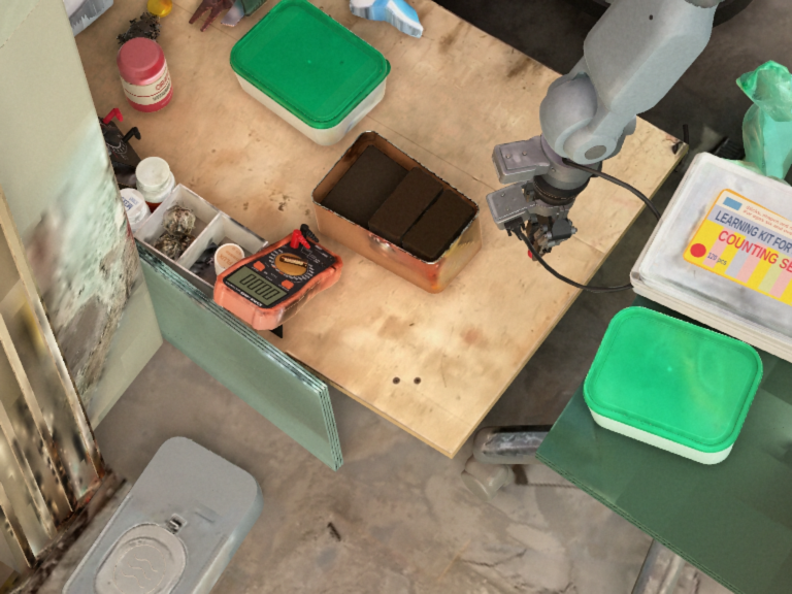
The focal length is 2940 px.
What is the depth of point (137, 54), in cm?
374.3
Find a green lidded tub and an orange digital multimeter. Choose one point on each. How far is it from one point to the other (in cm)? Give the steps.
Green lidded tub: at (362, 108), depth ≈ 376.1 cm
Orange digital multimeter: at (249, 284), depth ≈ 356.5 cm
Gap across the image ≈ 26.3 cm
Depth gap = 376.1 - 356.5 = 19.6 cm
Total distance = √(gap across the image² + depth gap²) = √(26.3² + 19.6²) = 32.8 cm
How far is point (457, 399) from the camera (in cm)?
359.9
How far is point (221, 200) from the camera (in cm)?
375.1
